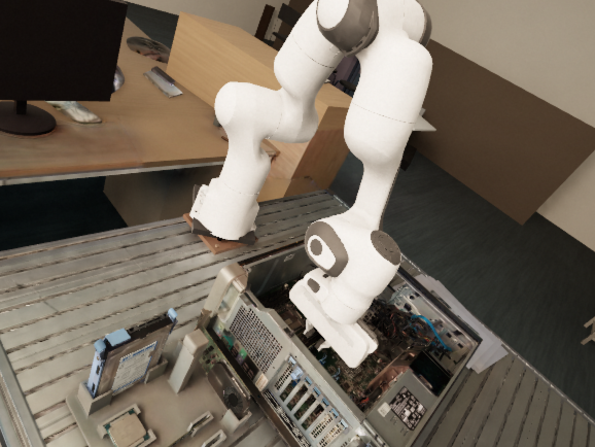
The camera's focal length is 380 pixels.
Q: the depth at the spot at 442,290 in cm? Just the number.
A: 130.3
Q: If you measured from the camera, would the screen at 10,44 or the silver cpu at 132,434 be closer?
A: silver cpu
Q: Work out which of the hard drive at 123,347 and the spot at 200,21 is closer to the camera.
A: hard drive at 123,347
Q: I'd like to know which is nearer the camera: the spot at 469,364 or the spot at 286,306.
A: spot at 286,306
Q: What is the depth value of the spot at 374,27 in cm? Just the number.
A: 54.3
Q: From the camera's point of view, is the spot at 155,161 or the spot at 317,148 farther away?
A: spot at 317,148
